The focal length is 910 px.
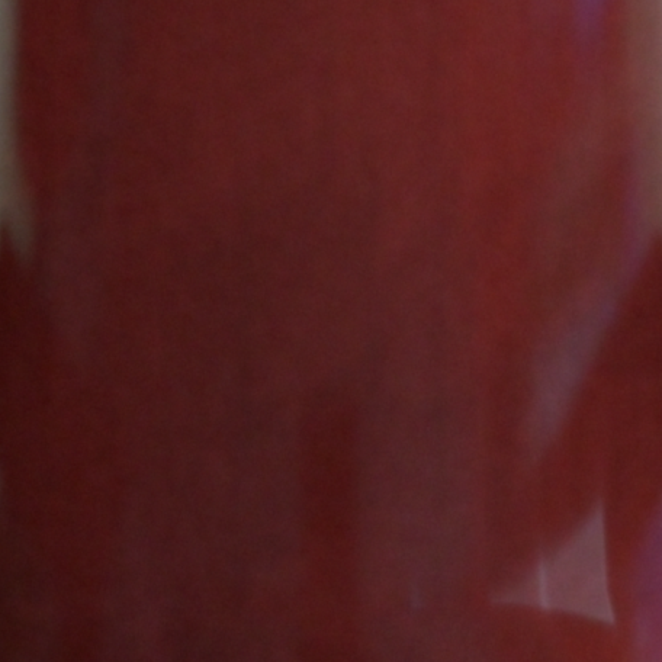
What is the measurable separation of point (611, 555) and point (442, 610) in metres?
0.015

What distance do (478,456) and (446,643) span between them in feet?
0.043

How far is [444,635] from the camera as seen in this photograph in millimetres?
61

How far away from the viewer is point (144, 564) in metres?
0.064

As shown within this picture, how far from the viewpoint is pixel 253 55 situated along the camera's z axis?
0.067 meters

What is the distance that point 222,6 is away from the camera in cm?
6.8

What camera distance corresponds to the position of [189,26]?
0.225 ft

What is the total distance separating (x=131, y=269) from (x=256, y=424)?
0.050 ft

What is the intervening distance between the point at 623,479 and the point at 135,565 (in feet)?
0.122

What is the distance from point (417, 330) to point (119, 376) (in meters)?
0.022

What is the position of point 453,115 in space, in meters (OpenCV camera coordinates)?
(0.009, -0.015, 0.067)

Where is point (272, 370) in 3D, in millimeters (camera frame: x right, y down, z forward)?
(-4, 3, 63)

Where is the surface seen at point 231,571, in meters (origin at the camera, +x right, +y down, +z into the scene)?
(-0.007, 0.017, 0.062)

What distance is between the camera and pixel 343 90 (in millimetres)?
66

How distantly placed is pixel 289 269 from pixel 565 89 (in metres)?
0.026

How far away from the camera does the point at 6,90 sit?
8.0 centimetres

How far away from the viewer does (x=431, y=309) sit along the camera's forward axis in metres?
0.064

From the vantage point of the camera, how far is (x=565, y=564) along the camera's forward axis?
0.065m
